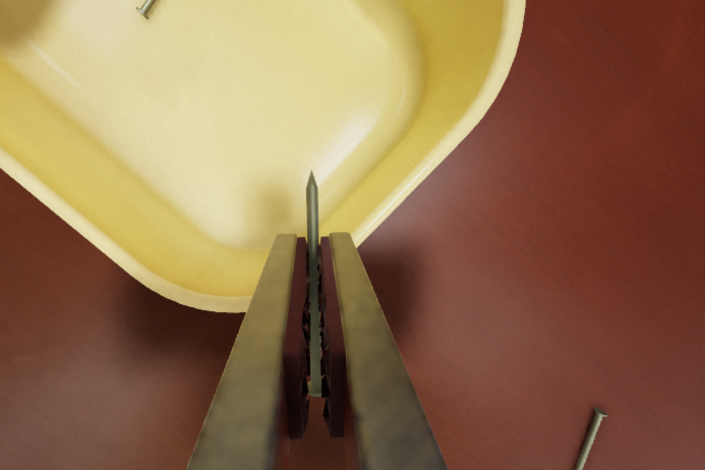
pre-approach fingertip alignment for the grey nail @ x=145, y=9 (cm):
left by 7.9; up by 8.3
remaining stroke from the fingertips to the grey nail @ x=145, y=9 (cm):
10.3
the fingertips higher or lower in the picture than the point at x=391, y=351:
higher
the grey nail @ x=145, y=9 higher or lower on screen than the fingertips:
higher
